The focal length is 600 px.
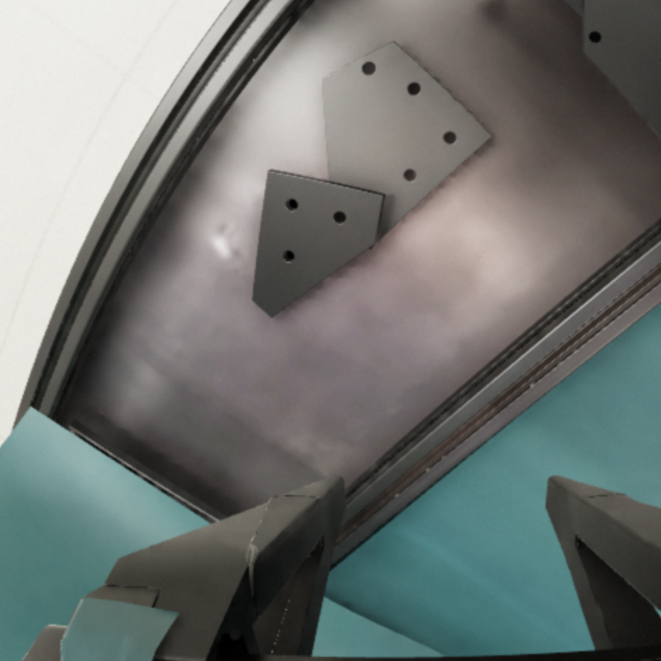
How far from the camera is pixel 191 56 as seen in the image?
20.4 centimetres

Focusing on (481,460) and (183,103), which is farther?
(481,460)

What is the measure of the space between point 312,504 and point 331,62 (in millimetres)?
163

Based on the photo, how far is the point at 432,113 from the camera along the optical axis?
0.208 meters

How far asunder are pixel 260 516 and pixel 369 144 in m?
0.149

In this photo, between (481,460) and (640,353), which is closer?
(640,353)

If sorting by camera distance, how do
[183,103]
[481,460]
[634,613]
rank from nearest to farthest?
[634,613] < [183,103] < [481,460]

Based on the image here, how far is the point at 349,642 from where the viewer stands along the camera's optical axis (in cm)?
30.8

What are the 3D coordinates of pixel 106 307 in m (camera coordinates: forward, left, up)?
(0.275, 0.107, 0.015)

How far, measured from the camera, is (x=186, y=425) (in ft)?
0.991

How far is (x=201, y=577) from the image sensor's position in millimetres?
88

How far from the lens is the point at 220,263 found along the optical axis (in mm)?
259

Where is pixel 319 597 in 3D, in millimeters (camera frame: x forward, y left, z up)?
(134, 4, -64)

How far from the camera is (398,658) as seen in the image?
0.258 feet

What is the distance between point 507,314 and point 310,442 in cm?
11.4

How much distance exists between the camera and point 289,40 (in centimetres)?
21.4

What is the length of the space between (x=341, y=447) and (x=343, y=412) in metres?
0.020
